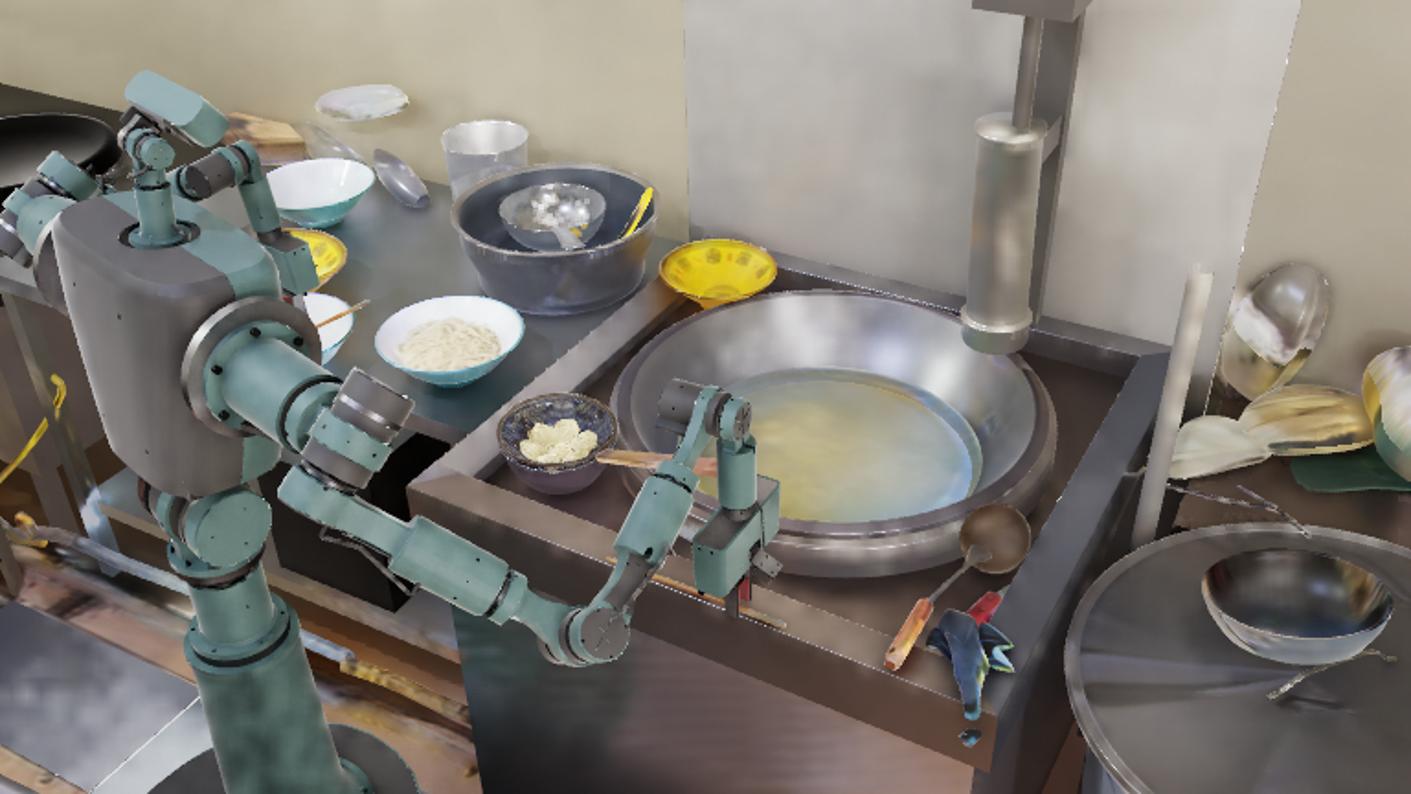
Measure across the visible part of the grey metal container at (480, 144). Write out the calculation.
True span ≈ 17.7 cm
Opposite edges: (446, 167), (525, 128)
Span in pixels = √((525 - 446)² + (167 - 128)²) = 88 px
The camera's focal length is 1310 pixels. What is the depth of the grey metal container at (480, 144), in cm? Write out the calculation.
Depth = focal length · true span / span in pixels = 1310 · 17.7 / 88 = 263.5 cm
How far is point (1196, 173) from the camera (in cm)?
203.9
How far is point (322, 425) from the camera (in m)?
1.345
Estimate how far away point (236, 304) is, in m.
1.445
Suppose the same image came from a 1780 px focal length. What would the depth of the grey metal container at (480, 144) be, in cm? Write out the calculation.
Depth = focal length · true span / span in pixels = 1780 · 17.7 / 88 = 358.0 cm
